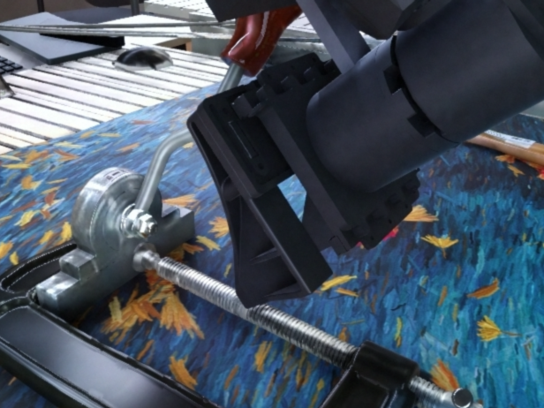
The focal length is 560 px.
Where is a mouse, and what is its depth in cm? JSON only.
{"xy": [147, 53], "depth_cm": 98.3}
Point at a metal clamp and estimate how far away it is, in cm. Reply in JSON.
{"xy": [117, 199], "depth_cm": 40.8}
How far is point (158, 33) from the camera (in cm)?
93.6
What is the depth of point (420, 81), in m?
0.217
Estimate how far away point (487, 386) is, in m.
0.361
